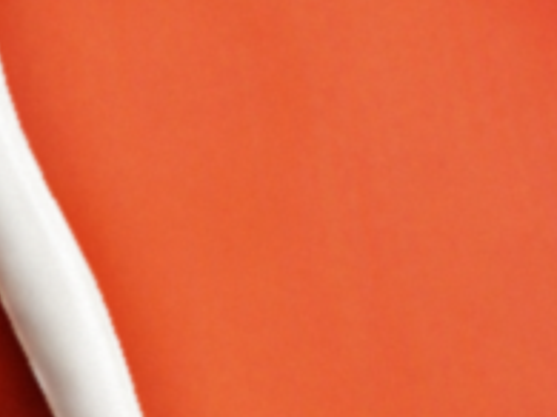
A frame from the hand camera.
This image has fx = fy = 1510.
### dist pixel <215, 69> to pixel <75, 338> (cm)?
Close to 3.7cm.

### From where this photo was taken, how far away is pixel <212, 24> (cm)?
Close to 15.8cm.

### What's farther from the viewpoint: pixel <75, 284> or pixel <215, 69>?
Farther: pixel <215, 69>

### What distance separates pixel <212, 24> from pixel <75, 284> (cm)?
It's about 3.7cm.

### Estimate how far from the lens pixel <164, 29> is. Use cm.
It's 15.7cm away.

